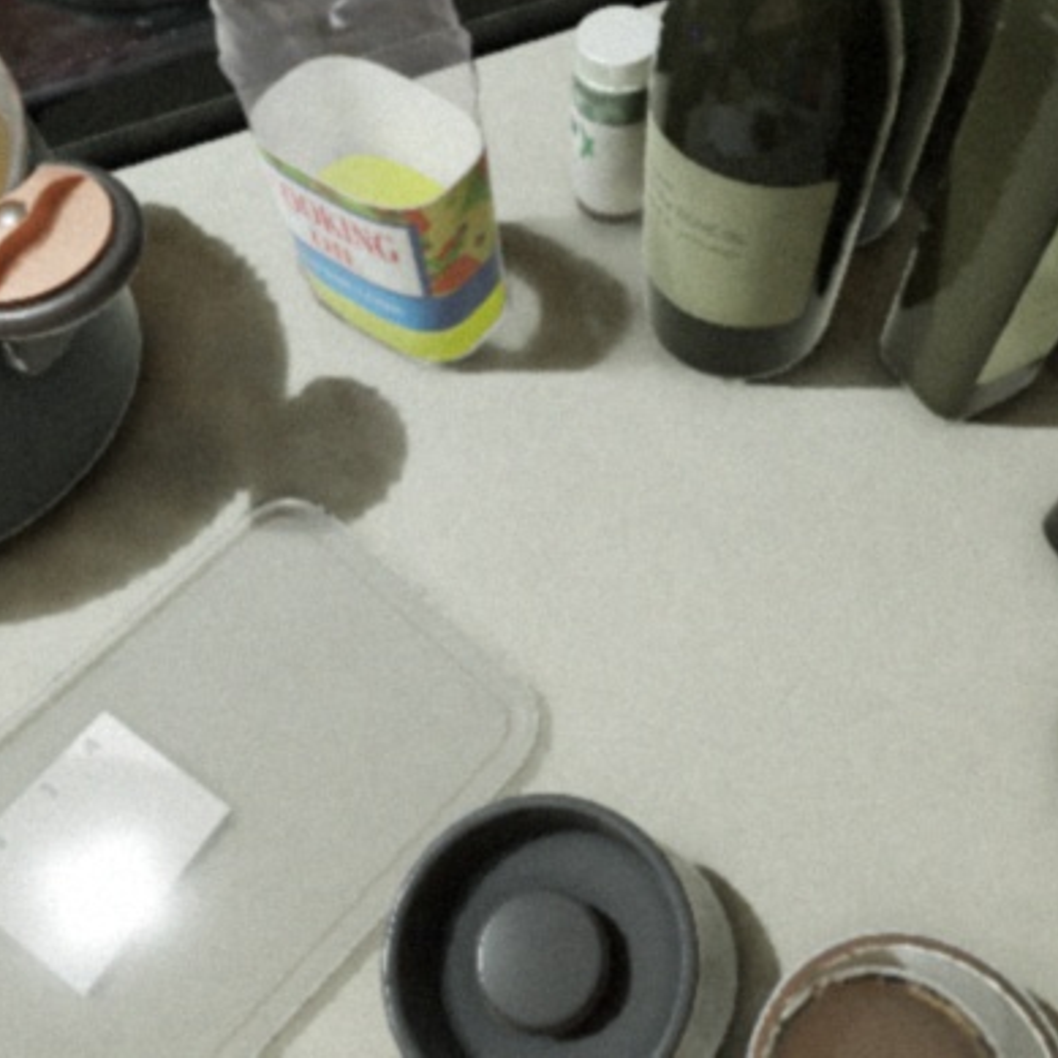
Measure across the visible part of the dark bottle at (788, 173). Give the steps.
Physical size ≈ 9.2 cm
Endpoints: (644, 167), (872, 178)
Size in the image = sqrt((872 - 644)^2 + (178 - 167)^2) = 228 px
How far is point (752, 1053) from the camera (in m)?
0.34
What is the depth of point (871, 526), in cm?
48.2
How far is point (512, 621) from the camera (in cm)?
46.3
